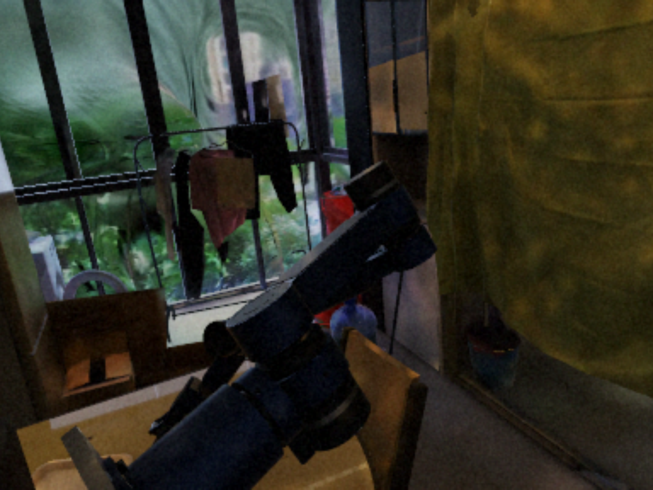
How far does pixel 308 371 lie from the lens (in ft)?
1.548

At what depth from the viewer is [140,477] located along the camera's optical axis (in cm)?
39.8

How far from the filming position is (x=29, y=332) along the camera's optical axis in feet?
6.373

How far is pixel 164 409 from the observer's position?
1.299 meters

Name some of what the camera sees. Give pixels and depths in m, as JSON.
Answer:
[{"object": "carton", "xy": [106, 363], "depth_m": 2.431}]

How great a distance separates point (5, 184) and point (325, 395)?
2.181 metres

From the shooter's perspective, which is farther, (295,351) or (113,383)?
(113,383)

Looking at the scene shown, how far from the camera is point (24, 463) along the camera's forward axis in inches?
16.45

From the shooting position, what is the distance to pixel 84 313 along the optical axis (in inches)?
98.08

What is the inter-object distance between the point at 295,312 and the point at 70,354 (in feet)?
8.025

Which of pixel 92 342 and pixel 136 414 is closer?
pixel 136 414

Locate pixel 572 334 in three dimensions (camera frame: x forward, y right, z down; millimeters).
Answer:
(1811, 931, 339)

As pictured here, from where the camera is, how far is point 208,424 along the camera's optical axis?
429 millimetres

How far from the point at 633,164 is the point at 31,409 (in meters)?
2.446

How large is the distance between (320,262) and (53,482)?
37.62 inches

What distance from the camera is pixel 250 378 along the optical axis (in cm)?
47.0

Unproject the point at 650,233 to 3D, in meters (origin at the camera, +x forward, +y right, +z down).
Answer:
(1.455, 0.983, -0.033)

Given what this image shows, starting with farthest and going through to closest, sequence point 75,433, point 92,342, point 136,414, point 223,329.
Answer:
point 92,342
point 136,414
point 223,329
point 75,433
